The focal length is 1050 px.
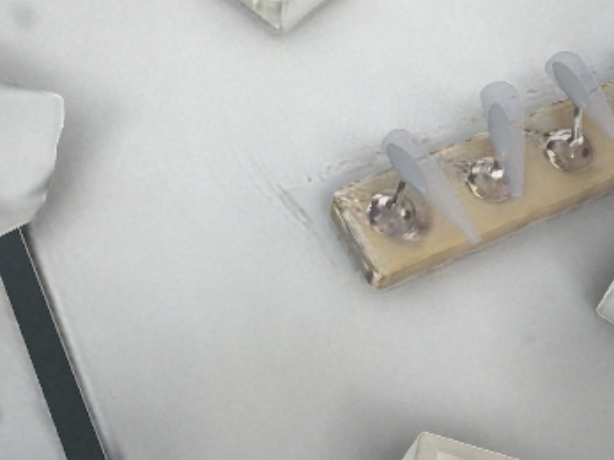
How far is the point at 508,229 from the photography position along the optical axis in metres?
0.237

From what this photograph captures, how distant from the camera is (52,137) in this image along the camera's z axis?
21.9 centimetres

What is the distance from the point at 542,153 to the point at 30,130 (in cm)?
11.4

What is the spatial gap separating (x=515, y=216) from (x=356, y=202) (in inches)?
1.41

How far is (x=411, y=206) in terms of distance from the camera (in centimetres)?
22.8

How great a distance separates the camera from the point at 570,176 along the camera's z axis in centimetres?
24.0

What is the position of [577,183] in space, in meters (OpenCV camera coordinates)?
(0.062, -0.011, 0.239)

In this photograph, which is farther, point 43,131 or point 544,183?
point 544,183

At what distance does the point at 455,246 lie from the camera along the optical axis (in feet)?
0.752

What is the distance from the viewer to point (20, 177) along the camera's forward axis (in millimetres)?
218

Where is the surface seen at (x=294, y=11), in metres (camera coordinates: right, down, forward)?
(-0.003, -0.054, 0.256)

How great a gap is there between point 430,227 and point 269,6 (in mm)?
70

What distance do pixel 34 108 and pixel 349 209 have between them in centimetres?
7.0

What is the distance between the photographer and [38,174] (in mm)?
218

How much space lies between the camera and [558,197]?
0.237 meters

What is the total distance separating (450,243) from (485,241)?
0.012 metres

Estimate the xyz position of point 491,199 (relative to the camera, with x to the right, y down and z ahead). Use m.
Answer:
(0.041, -0.007, 0.234)

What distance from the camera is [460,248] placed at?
0.233m
